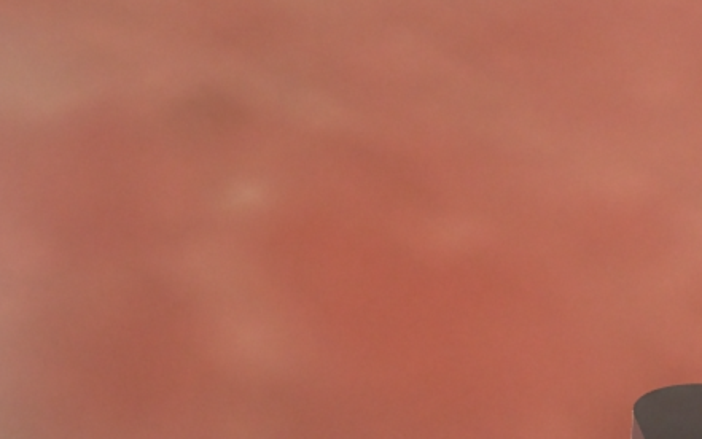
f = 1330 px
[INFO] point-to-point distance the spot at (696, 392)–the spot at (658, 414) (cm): 1
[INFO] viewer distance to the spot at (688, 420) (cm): 18
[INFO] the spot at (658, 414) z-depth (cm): 19
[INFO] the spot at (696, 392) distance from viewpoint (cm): 19
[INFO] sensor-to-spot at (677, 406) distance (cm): 19
